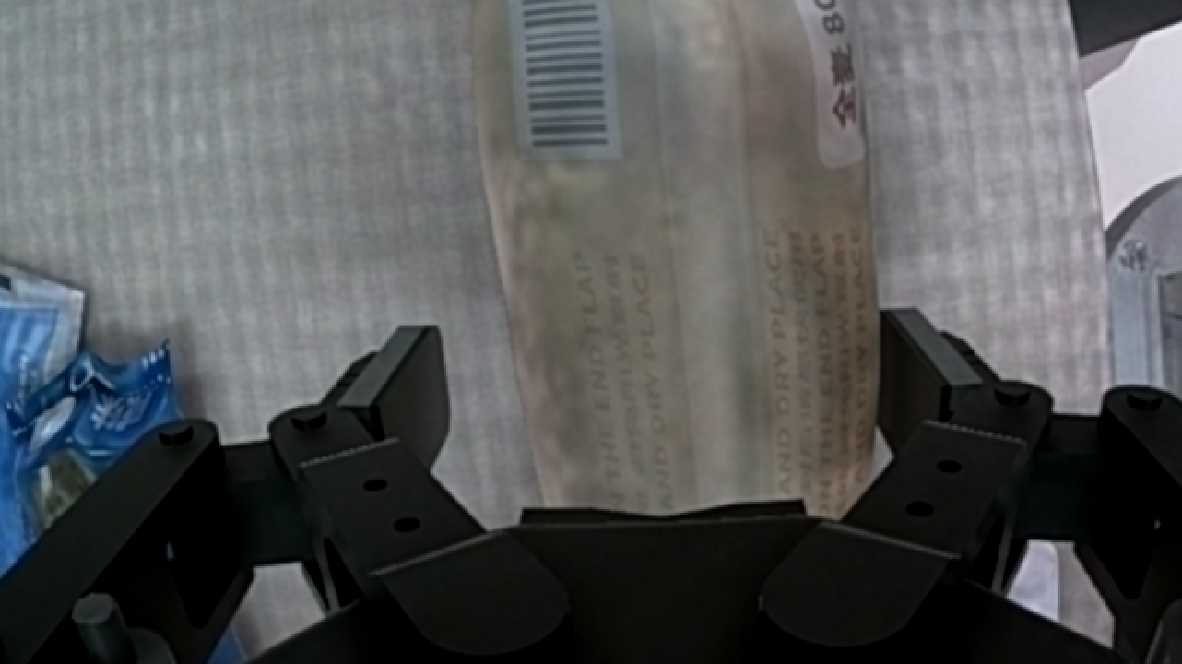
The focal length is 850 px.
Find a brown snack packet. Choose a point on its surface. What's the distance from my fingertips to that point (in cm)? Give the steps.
Where the fingertips would meet: at (659, 361), depth ≈ 15.4 cm
Brown snack packet: at (629, 26), depth ≈ 12.7 cm
Forward = object depth − fingertip depth = 12.7 − 15.4 = -2.7 cm
Right of the fingertips ≈ -0.6 cm
Down from the fingertips ≈ -5.6 cm
Straight-line distance = √(forward² + right² + down²) = √((-2.7)² + (-0.6)² + (-5.6)²) = 6.2 cm
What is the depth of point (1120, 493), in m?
0.093
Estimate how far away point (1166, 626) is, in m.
0.064
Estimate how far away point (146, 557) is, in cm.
8.0
